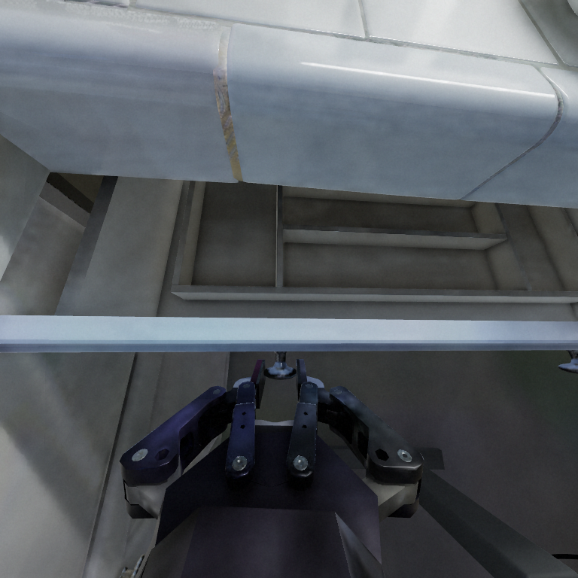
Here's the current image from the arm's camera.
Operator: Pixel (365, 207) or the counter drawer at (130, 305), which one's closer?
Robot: The counter drawer at (130, 305).
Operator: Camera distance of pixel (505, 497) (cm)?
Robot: The depth is 84.6 centimeters.
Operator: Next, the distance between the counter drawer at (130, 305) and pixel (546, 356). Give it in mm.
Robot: Around 1780 millimeters, point to point.
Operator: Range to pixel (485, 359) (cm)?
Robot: Approximately 101.8 centimeters.
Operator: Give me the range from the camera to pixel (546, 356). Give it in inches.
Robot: About 41.5 inches.
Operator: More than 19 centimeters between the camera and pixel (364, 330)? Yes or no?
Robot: no
